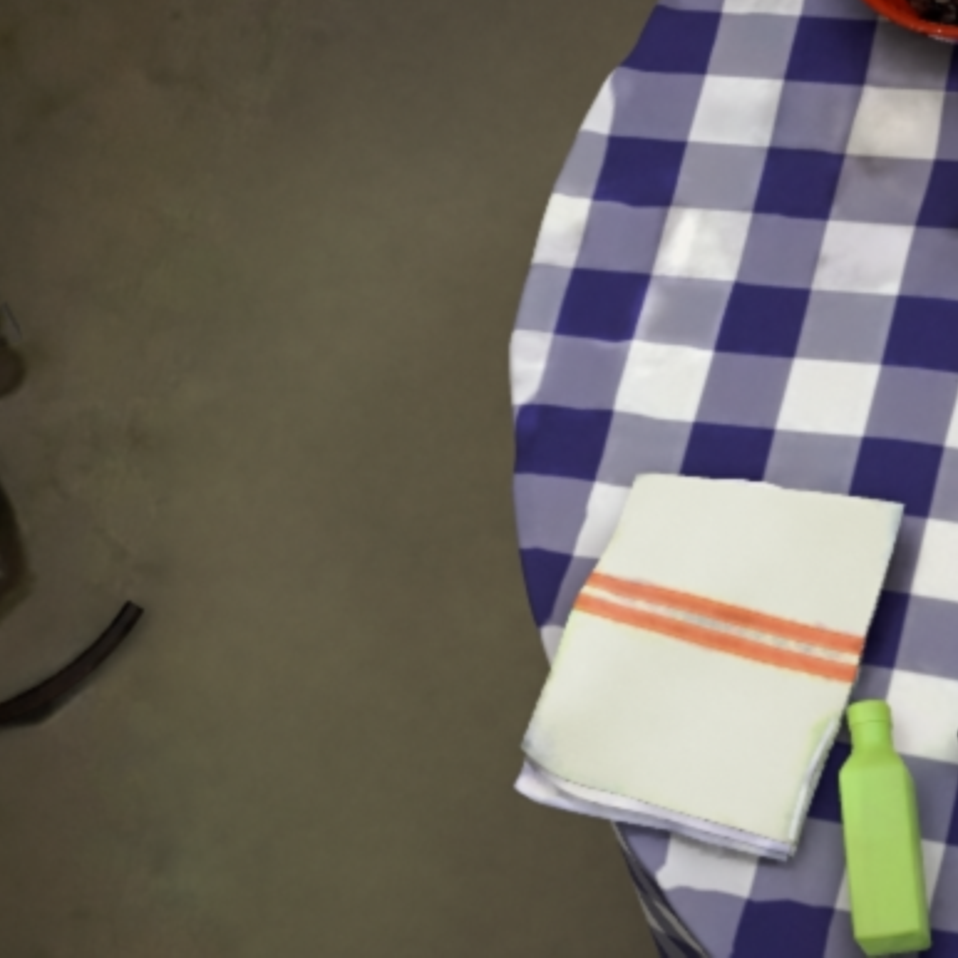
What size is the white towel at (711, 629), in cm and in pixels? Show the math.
Real size ≈ 18.1 cm
Edges: (658, 828), (751, 481)
Apparent size = √((751 − 658)² + (828 − 481)²) = 359 px
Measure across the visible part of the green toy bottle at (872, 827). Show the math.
Real size ≈ 3.5 cm
Edges: (844, 830), (918, 823)
Apparent size = √((918 − 844)² + (830 − 823)²) = 74 px
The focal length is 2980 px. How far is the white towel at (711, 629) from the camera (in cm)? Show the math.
Depth = focal length × real size ÷ apparent size = 2980 × 18.1 ÷ 359 = 150.2 cm
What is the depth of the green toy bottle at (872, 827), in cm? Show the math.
Depth = focal length × real size ÷ apparent size = 2980 × 3.5 ÷ 74 = 140.9 cm
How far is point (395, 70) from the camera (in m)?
2.601
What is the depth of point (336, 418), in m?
2.478
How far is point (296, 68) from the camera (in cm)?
263.3
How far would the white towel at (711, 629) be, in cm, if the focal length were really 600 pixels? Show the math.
Depth = focal length × real size ÷ apparent size = 600 × 18.1 ÷ 359 = 30.3 cm
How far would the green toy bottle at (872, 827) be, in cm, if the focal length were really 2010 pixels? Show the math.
Depth = focal length × real size ÷ apparent size = 2010 × 3.5 ÷ 74 = 95.1 cm
